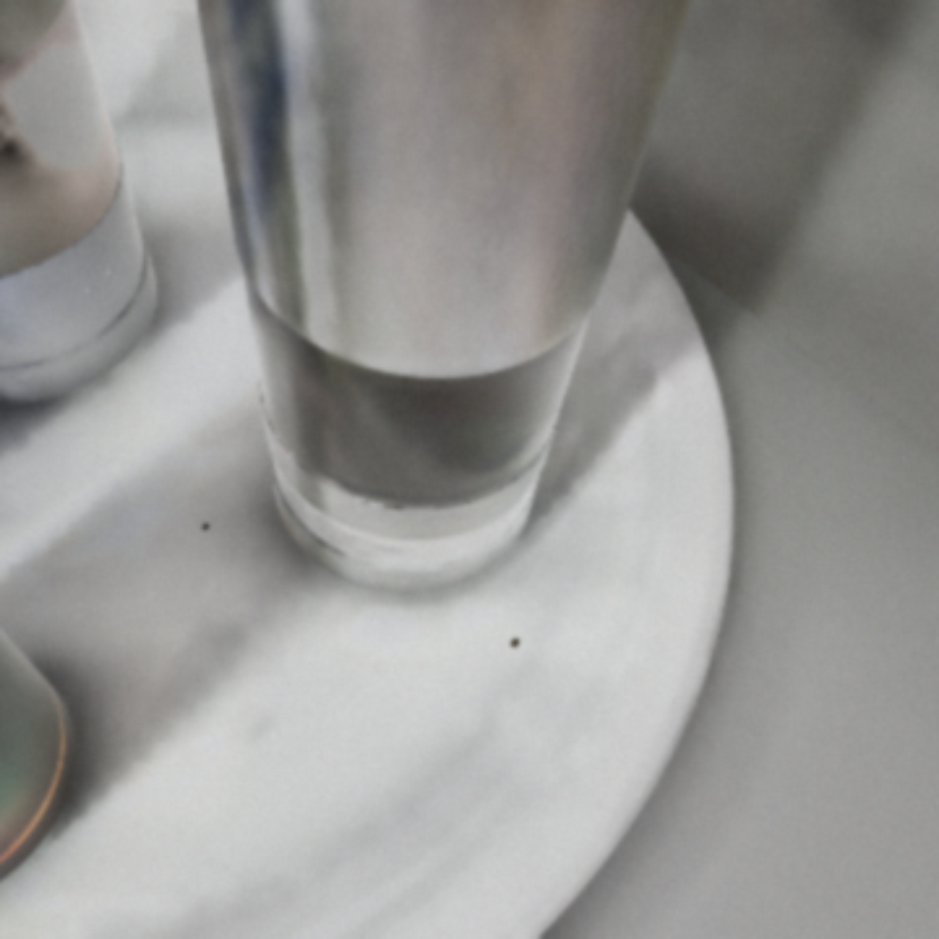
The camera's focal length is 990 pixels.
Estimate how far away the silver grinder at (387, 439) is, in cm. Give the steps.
True span ≈ 4.4 cm
Opposite edges: (263, 424), (544, 458)
Span in pixels = √((544 - 263)² + (458 - 424)²) = 283 px
Depth = focal length · true span / span in pixels = 990 · 4.4 / 283 = 15.4 cm
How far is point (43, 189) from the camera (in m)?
0.151
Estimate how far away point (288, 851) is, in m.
0.158
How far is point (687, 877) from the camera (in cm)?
17.2
